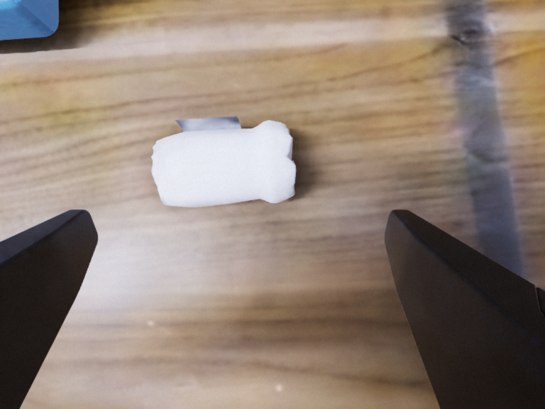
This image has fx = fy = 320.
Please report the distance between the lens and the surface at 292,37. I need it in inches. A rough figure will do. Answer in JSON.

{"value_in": 6}

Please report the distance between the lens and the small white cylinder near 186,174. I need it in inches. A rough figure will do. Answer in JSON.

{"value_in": 5}

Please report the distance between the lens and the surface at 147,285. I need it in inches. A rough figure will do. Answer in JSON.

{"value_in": 6}

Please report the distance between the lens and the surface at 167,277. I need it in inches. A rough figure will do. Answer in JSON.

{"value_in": 6}

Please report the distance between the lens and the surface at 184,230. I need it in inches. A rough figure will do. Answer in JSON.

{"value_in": 6}

